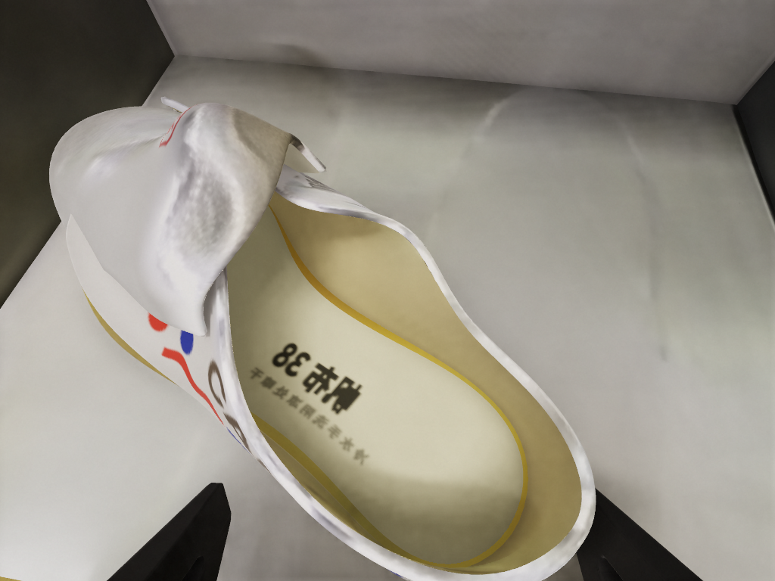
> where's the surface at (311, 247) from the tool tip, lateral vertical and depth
Left 3.4 centimeters, up 3.7 centimeters, forward 8.6 centimeters
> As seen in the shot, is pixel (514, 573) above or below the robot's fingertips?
Below
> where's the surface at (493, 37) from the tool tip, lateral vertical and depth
Right 6.0 centimeters, up 12.3 centimeters, forward 20.6 centimeters
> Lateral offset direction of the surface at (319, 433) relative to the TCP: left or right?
Left
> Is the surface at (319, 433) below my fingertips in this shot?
No
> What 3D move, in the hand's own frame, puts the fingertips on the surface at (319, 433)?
Left 2.7 centimeters, down 1.2 centimeters, forward 3.2 centimeters
